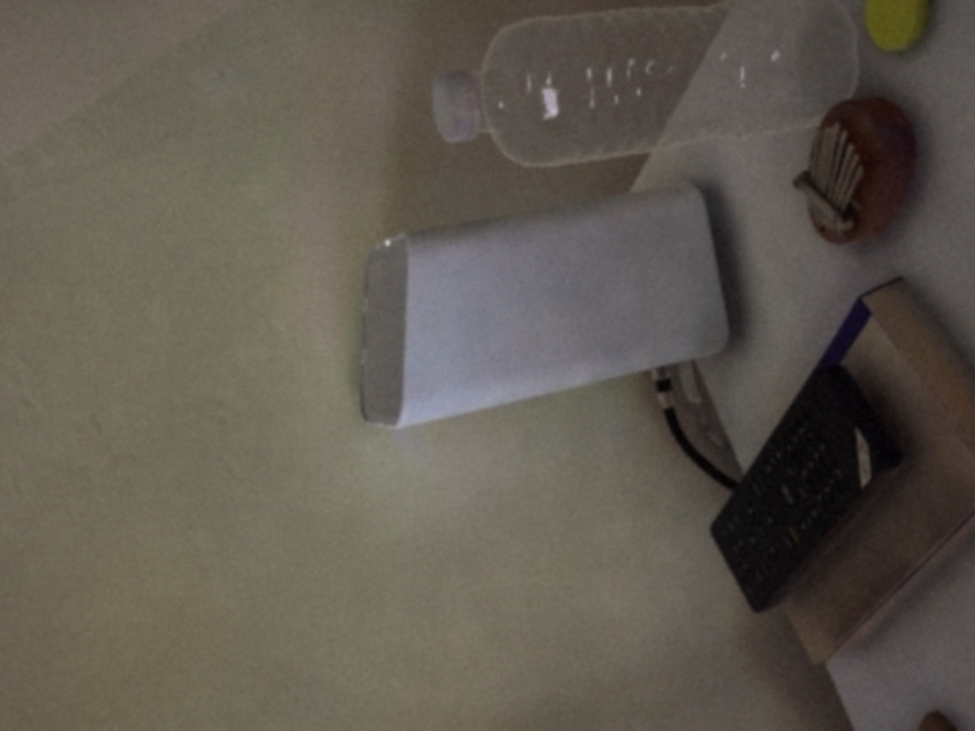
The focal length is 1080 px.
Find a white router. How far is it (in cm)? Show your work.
Location: (616, 258)
Edge pixels: (364, 336), (733, 268)
Apparent span = sqrt((733 - 364)**2 + (336 - 268)**2) = 375 px
Real span ~ 22.0 cm
Depth = focal length * real span / apparent span = 1080 * 22.0 / 375 = 63.4 cm
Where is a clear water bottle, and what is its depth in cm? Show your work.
Location: (770, 76)
Edge pixels: (656, 8), (676, 146)
Apparent span = sqrt((676 - 656)**2 + (146 - 8)**2) = 139 px
Real span ~ 6.0 cm
Depth = focal length * real span / apparent span = 1080 * 6.0 / 139 = 46.6 cm
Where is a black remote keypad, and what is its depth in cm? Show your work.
Location: (774, 520)
Edge pixels: (757, 456), (848, 528)
Apparent span = sqrt((848 - 757)**2 + (528 - 456)**2) = 116 px
Real span ~ 5.8 cm
Depth = focal length * real span / apparent span = 1080 * 5.8 / 116 = 54.0 cm
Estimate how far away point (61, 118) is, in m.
0.723
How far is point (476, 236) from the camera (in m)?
0.580
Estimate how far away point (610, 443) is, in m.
0.713
